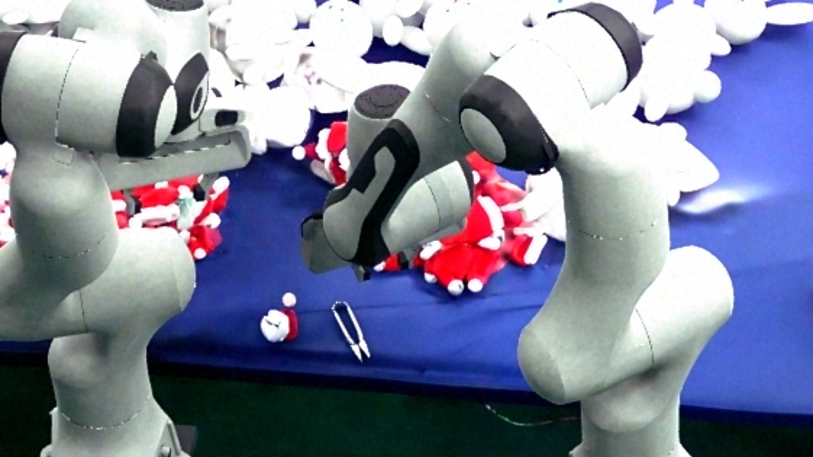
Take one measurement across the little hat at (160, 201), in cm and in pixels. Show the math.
Physical span ≈ 4.5 cm
Opposite edges: (160, 187), (162, 223)
Span in pixels = √((162 − 160)² + (223 − 187)²) = 36 px
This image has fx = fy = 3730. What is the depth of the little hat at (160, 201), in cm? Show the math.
Distance = focal length × physical span ÷ span in pixels = 3730 × 4.5 ÷ 36 = 466.2 cm
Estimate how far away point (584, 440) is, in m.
4.25
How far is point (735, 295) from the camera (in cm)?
457.9
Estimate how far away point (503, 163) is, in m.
3.89
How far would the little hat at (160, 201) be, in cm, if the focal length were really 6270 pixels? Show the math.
Distance = focal length × physical span ÷ span in pixels = 6270 × 4.5 ÷ 36 = 783.8 cm
